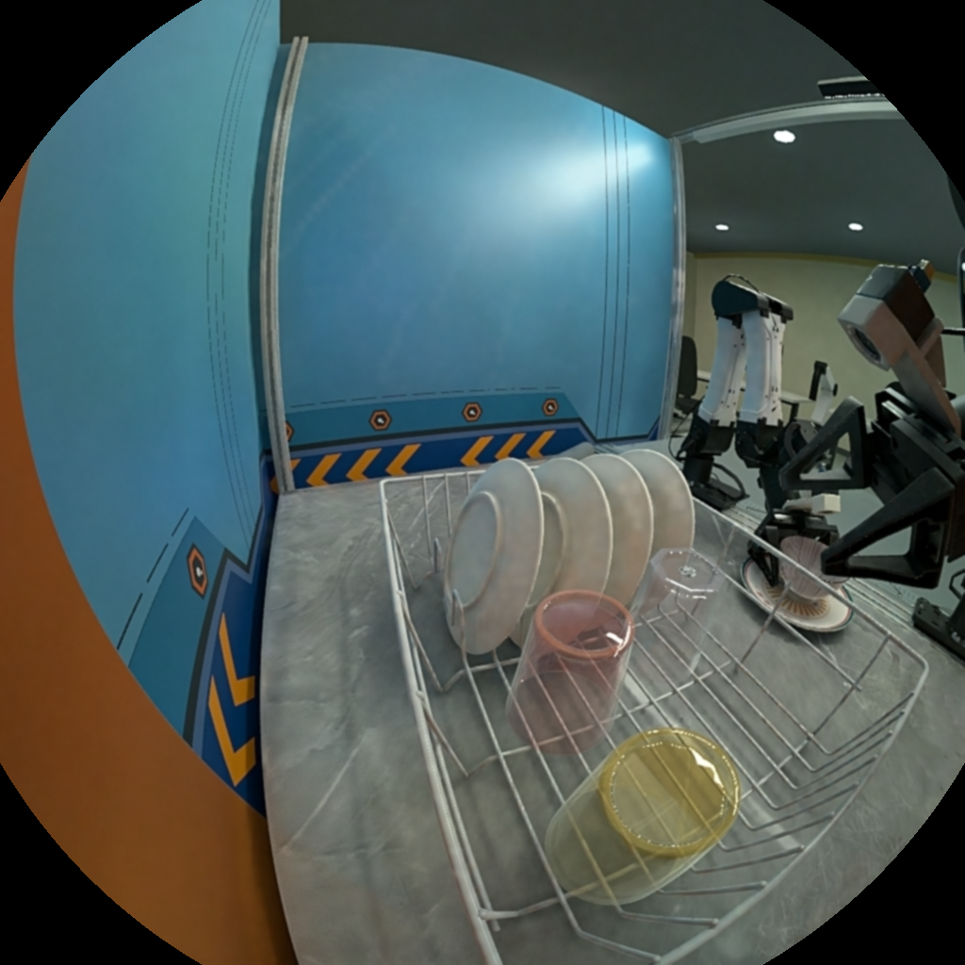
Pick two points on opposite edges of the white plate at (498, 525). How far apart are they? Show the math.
Actual size ~ 17.3 cm
Edge pixels: (473, 653), (512, 458)
Size in the image = sqrt((512 - 473)**2 + (653 - 458)**2) = 199 px
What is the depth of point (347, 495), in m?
0.654
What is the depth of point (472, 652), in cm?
30.7
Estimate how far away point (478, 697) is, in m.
0.256
